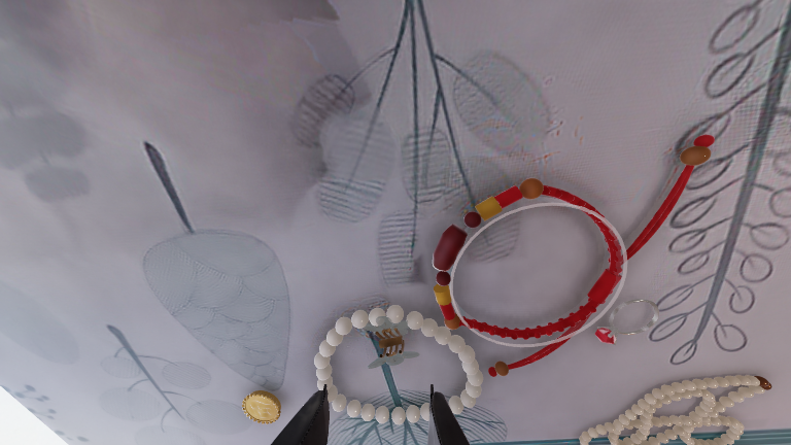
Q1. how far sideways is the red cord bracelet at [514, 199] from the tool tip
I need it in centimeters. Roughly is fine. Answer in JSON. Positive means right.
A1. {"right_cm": 4}

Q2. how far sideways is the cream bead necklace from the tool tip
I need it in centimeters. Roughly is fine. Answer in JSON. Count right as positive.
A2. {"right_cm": 15}

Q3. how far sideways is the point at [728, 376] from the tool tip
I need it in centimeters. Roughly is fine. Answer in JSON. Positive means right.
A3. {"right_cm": 15}

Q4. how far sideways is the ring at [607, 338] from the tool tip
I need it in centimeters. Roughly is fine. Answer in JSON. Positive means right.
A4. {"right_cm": 9}

